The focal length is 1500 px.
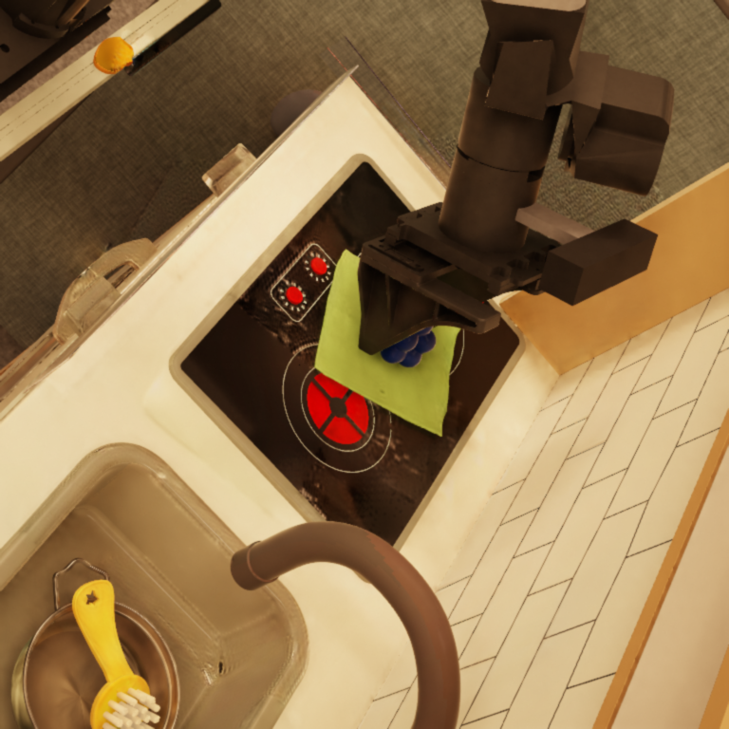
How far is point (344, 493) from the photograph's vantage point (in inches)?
37.67

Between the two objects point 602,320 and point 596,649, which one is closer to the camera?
point 596,649

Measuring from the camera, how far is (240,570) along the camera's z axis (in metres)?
0.783

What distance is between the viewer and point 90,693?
0.859 m

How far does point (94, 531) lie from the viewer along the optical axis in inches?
35.62

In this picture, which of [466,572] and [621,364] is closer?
[466,572]

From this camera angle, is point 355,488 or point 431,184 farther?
point 431,184

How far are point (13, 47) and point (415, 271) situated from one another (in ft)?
0.916

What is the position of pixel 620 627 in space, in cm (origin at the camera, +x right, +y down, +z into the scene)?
(13.0, 13.4, 76.2)

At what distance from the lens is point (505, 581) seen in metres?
0.913

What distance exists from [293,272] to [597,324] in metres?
0.245

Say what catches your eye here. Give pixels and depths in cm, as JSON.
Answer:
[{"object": "yellow utensil", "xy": [118, 712], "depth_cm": 84.8}]

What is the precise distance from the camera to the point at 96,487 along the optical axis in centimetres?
87.7

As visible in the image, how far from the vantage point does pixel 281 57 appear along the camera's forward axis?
1.248 metres

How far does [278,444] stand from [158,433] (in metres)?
0.085

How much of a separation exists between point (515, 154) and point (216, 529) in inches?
11.32

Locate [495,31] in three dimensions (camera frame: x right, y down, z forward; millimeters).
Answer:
(74, -186, 841)

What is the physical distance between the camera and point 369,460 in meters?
0.982
